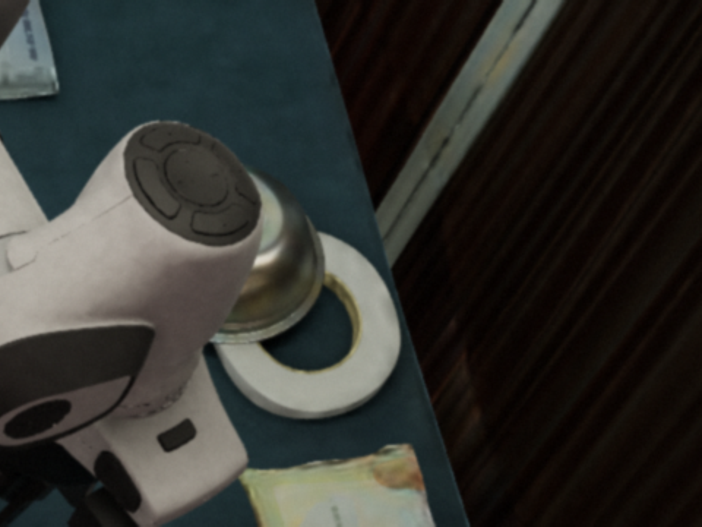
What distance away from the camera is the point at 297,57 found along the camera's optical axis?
6.768 ft

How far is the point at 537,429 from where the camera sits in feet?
6.575

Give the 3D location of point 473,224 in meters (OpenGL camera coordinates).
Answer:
(0.083, 0.026, -2.124)

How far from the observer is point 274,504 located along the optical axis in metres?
1.811

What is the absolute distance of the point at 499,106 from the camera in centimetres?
213.9

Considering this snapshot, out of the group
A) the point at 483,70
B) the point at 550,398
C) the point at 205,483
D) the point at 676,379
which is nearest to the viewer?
the point at 205,483

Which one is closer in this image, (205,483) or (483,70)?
(205,483)

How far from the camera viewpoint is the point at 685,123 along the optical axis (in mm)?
1800

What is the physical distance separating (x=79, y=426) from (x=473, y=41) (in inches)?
30.91

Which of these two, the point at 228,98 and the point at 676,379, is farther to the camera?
the point at 228,98

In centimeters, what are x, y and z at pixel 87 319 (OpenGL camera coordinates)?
(-11.6, -2.5, -138.4)

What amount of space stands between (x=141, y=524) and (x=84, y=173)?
511mm

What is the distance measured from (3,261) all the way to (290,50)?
70.8 centimetres

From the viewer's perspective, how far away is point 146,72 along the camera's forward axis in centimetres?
202.3

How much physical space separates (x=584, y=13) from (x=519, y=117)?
11.6 cm

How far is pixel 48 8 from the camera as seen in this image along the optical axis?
6.650ft

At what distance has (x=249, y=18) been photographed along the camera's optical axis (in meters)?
2.068

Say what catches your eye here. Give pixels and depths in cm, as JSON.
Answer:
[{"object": "white ring", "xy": [256, 374], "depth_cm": 191.7}]
